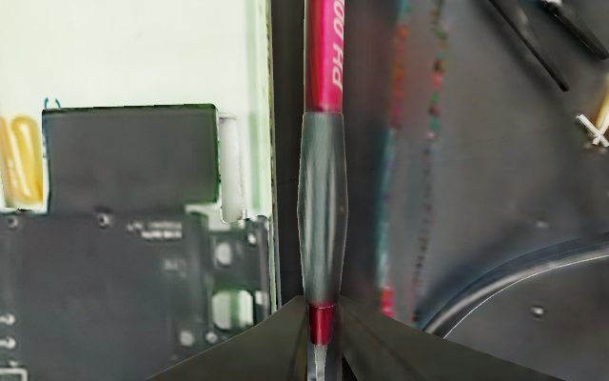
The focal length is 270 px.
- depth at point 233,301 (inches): 2.7
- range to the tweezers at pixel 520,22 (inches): 2.4
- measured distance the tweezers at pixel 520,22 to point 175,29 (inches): 3.2
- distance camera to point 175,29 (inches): 2.6
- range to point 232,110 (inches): 2.7
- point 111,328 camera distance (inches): 2.7
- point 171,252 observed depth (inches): 2.7
